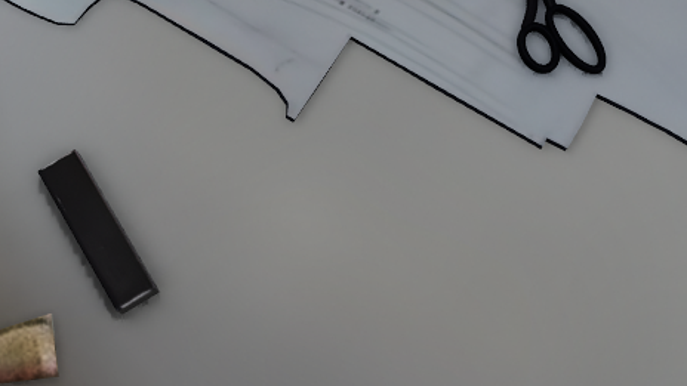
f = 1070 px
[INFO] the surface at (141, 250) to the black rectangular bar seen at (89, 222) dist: 5 centimeters
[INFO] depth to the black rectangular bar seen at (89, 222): 98 centimeters
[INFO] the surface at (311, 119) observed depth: 103 centimeters
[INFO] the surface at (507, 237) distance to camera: 100 centimeters
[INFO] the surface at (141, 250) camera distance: 100 centimeters
